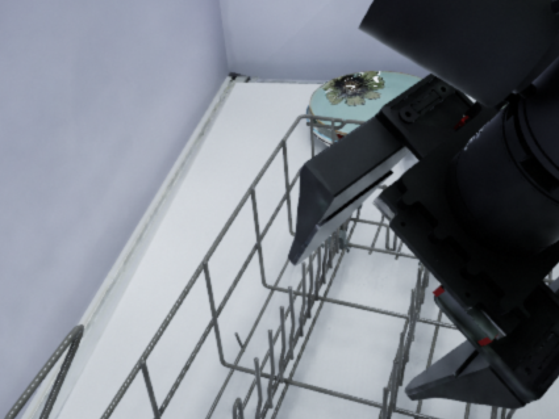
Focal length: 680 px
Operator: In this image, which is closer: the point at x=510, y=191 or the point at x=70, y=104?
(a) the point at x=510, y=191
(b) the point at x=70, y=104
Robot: (a)
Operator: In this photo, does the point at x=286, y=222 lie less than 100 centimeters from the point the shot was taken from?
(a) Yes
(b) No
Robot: (a)
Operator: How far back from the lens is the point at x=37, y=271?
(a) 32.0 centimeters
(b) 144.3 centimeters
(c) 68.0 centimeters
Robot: (c)
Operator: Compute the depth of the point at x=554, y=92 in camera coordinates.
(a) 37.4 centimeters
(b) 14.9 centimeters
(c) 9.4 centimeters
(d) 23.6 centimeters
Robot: (d)
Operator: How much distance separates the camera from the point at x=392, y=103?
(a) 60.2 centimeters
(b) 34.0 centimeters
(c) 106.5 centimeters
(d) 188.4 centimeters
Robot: (b)
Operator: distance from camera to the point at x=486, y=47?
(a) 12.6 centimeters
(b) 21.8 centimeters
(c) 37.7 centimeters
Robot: (b)
